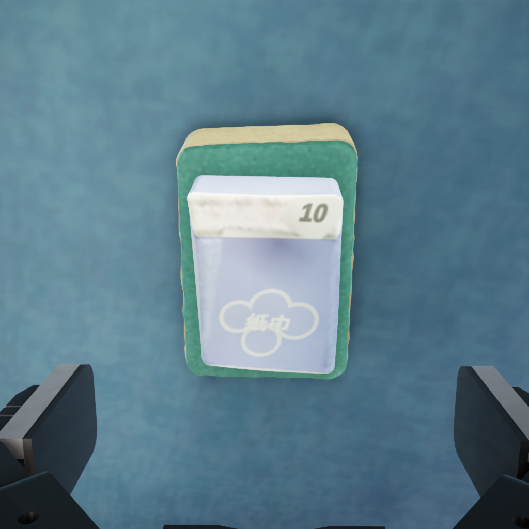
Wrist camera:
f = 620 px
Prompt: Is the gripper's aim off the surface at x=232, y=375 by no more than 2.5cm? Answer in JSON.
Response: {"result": false}

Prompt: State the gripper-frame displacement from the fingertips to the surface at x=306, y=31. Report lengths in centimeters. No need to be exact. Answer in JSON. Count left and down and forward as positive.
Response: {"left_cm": -1, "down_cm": -10, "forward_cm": 11}

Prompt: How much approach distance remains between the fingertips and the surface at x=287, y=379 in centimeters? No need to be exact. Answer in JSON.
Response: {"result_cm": 14}

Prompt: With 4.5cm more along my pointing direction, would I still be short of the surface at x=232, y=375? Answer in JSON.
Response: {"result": true}

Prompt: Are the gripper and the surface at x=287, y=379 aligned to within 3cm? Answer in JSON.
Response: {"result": false}

